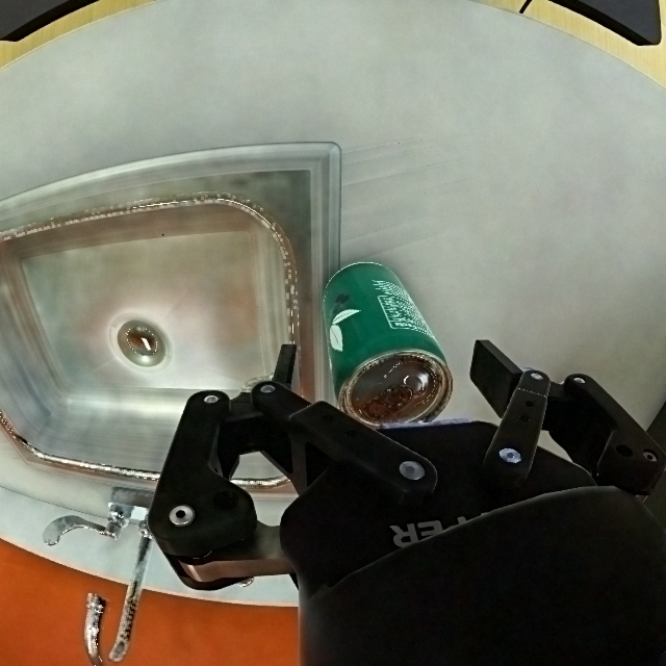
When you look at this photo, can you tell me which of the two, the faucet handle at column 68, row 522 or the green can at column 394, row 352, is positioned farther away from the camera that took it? The faucet handle.
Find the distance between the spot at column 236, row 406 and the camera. About 4.3 inches.
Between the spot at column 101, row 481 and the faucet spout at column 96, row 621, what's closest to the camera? The faucet spout at column 96, row 621.
